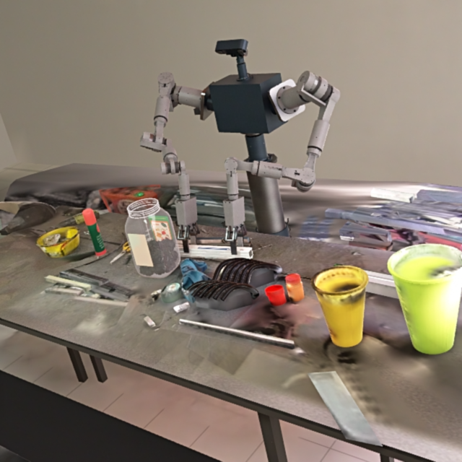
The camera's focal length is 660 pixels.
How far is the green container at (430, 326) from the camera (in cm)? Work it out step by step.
True size ≈ 29.9 cm
Edge pixels: (424, 243), (424, 352)
Size in the image = 352 − 243 = 109 px
Depth = focal length × true size / size in the image = 660 × 29.9 / 109 = 181.0 cm
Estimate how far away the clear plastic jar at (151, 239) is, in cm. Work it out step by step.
True size ≈ 30.8 cm
Edge pixels: (141, 199), (161, 277)
Size in the image = √((161 − 141)² + (277 − 199)²) = 81 px
Depth = focal length × true size / size in the image = 660 × 30.8 / 81 = 251.0 cm
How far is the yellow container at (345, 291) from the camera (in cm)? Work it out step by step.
True size ≈ 23.3 cm
Edge pixels: (340, 265), (340, 346)
Size in the image = 346 − 265 = 81 px
Depth = focal length × true size / size in the image = 660 × 23.3 / 81 = 189.9 cm
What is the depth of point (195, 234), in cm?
261.4
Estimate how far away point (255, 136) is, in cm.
296.0
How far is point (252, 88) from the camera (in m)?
2.714
